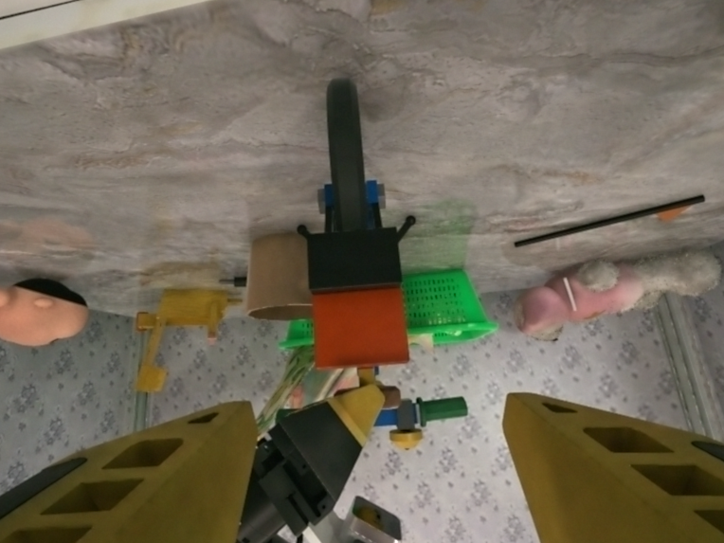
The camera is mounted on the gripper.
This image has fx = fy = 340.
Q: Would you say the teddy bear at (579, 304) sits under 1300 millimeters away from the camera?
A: Yes.
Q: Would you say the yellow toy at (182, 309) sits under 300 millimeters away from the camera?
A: No.
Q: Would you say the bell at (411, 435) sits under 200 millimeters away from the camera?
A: No.
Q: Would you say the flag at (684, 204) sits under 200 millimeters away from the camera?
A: No.
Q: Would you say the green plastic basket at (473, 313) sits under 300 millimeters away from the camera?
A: No.
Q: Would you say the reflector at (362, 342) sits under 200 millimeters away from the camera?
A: Yes.
